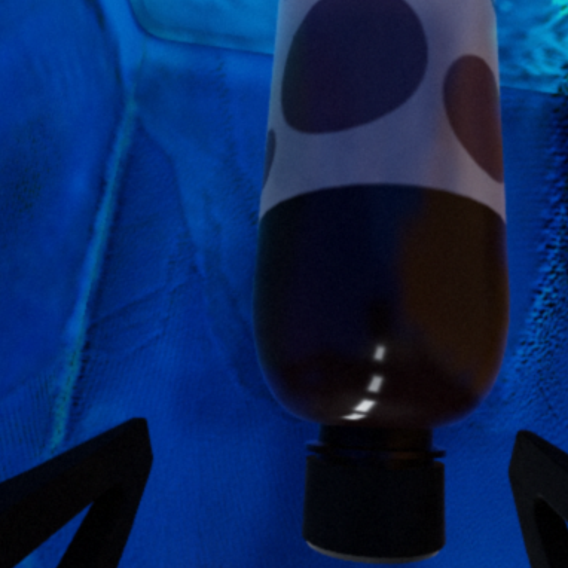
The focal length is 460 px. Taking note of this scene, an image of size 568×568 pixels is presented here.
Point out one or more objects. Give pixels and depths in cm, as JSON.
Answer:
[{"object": "prune juice bottle", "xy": [365, 162], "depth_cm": 9.3}]

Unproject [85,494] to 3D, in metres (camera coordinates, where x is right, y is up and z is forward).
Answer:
(-0.035, -0.039, 0.090)

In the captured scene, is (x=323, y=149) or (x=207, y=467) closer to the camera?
(x=323, y=149)

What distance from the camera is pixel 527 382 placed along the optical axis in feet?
0.64

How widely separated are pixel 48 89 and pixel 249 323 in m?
0.11

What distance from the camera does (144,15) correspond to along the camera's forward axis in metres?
0.21

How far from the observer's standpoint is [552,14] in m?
0.18

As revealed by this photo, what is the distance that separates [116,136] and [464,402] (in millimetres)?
181

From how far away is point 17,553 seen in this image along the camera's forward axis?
0.07 metres

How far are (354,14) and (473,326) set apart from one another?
0.246 feet

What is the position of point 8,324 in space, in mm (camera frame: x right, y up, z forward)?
(-82, -13, 153)

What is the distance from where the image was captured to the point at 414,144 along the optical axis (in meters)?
0.09

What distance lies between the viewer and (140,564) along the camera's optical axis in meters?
0.18

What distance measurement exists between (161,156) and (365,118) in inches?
5.41

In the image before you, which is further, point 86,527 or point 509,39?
point 509,39

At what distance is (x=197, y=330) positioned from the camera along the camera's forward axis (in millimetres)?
199

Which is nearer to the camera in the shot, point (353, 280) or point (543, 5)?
point (353, 280)

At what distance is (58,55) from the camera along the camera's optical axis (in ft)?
0.52
